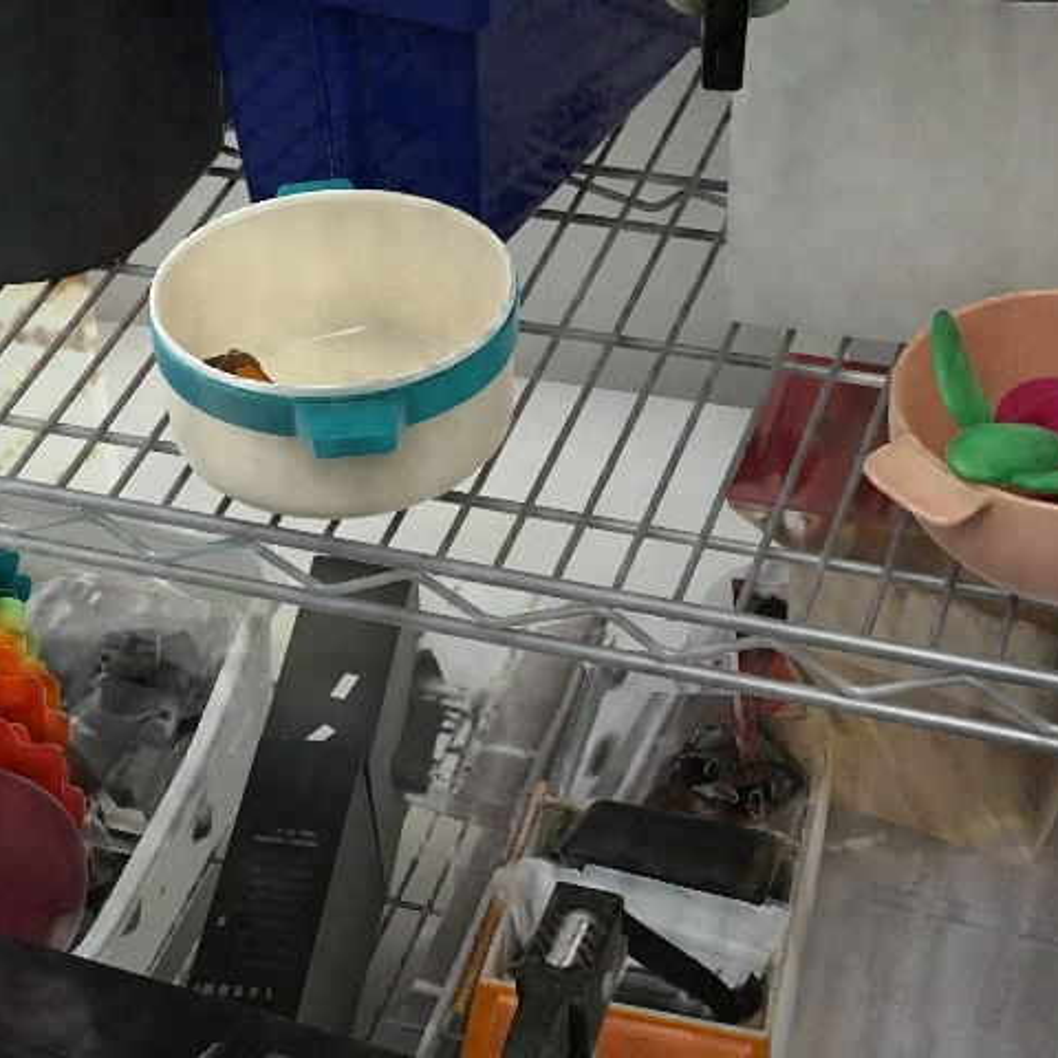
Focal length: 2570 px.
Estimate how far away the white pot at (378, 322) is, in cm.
85.2
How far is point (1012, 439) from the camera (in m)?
0.760
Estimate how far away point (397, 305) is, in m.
0.937
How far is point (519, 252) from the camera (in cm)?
211.0
